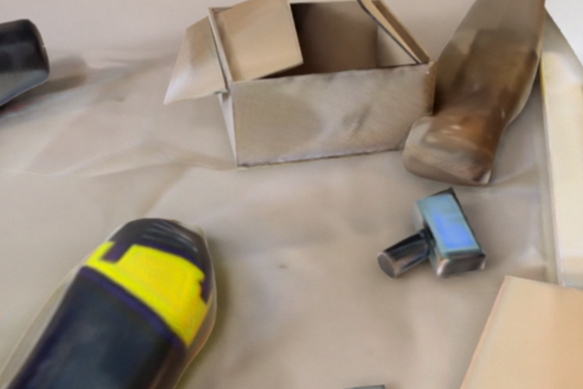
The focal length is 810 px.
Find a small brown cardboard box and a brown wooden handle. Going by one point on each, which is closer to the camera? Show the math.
Small brown cardboard box: at (287, 52), depth ≈ 31.9 cm
Brown wooden handle: at (504, 47), depth ≈ 36.3 cm
Comparison: 31.9 < 36.3
Answer: small brown cardboard box
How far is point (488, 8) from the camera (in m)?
0.394
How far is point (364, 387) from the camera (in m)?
0.241
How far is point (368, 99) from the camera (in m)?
0.320
